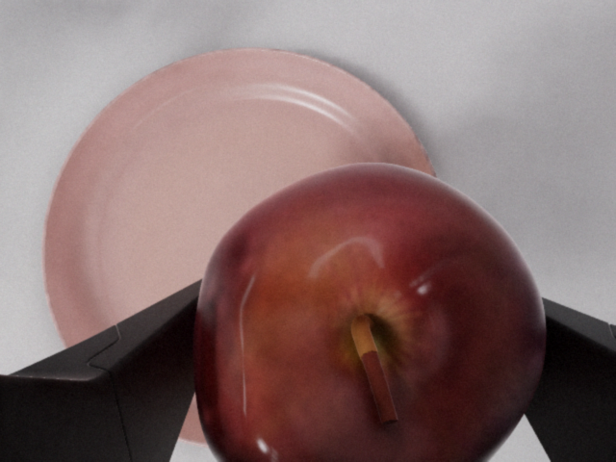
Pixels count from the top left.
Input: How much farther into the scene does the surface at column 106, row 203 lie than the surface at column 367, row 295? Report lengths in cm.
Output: 13.3 centimetres.
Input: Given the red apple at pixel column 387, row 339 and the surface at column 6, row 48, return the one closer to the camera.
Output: The red apple at pixel column 387, row 339.
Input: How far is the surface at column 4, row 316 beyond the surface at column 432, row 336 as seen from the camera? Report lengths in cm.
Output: 13.6 centimetres.
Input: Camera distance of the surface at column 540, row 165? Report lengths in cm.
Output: 21.6 centimetres.
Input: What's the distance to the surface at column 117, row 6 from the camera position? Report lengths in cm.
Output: 23.9 centimetres.
